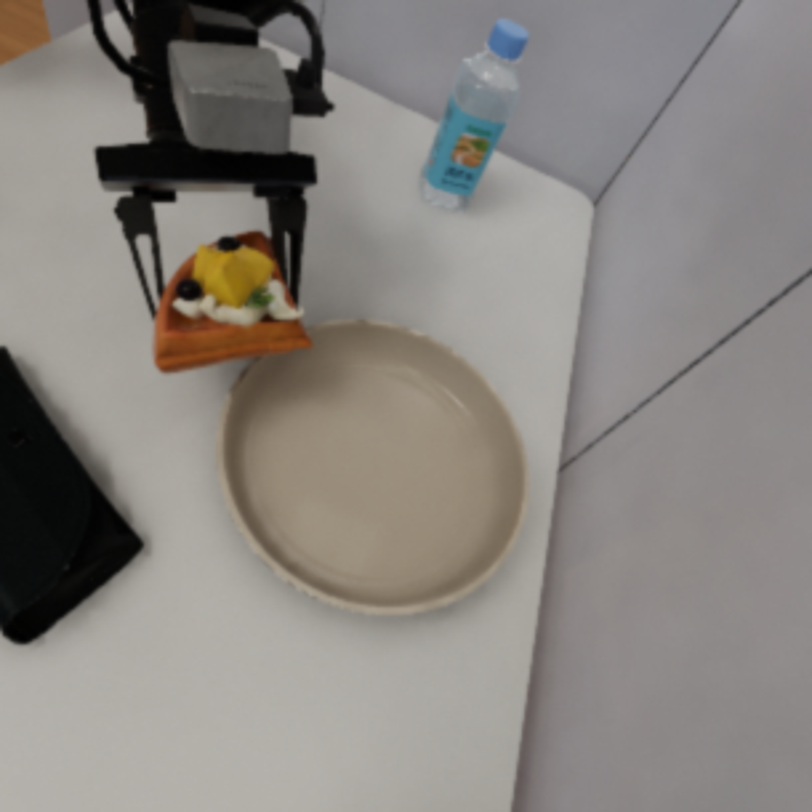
the clear water bottle at (459, 131) major axis length - 14.7 cm.
the beige round plate real width - 20.7 cm.
the triangular pastry width (real) - 7.1 cm.
the clear water bottle at (459, 131) grasp width - 5.9 cm.
